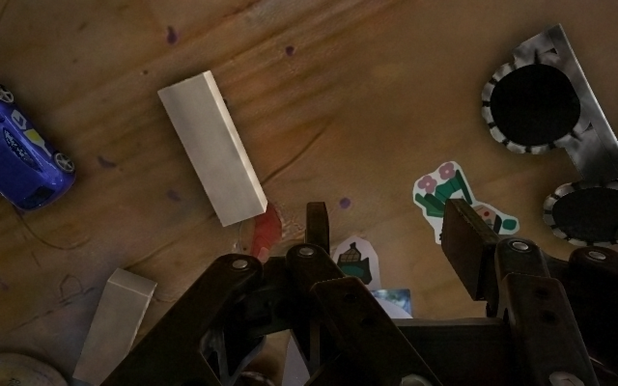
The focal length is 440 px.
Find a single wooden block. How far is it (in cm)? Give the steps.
Location: (118, 318)
Edges: (92, 320), (135, 338)
Size in pixels = √((135 - 92)² + (338 - 320)²) = 47 px
Actual size ≈ 2.5 cm
Distance from the camera = focal length × actual size / size in pixels = 440 × 2.5 / 47 = 23.4 cm
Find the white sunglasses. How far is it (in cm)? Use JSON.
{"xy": [550, 96], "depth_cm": 20.2}
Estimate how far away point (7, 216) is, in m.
0.242
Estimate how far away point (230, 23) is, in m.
0.208
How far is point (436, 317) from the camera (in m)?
0.269
